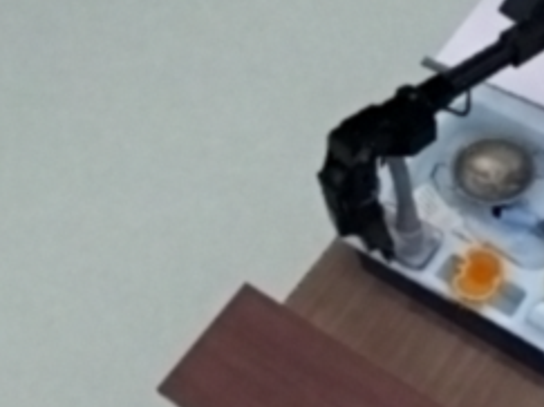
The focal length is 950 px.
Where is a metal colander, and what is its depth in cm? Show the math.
Pixel: (491, 166)
Edges: (481, 203), (506, 136)
Apparent size = √((506 − 481)² + (203 − 136)²) = 72 px
True size ≈ 8.8 cm
Distance from the camera = focal length × true size ÷ apparent size = 950 × 8.8 ÷ 72 = 116.1 cm
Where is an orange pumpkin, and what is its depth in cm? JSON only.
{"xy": [489, 271], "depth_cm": 99.6}
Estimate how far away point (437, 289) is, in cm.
102.6
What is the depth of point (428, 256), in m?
1.042
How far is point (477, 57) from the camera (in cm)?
91.9
